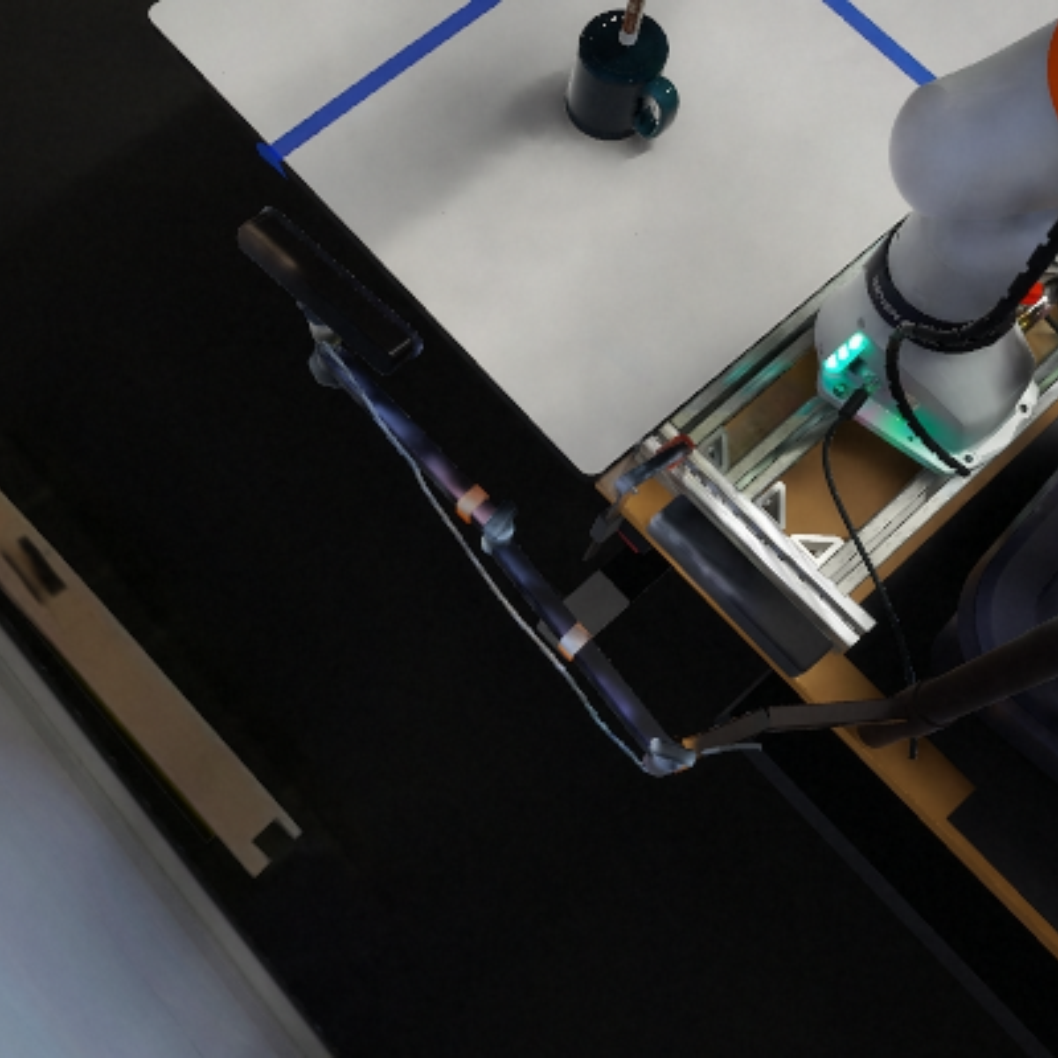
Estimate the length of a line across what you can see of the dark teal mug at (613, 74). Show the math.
True size ≈ 9.6 cm
Endpoints: (571, 74), (663, 74)
Size in pixels = 663 - 571 = 92 px
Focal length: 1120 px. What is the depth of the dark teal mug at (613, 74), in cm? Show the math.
Depth = focal length * true size / size in pixels = 1120 * 9.6 / 92 = 116.9 cm
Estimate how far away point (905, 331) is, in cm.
87.9
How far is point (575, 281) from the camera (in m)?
1.202
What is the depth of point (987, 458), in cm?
107.3
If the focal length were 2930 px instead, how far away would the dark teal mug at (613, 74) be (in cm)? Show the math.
Depth = focal length * true size / size in pixels = 2930 * 9.6 / 92 = 305.7 cm
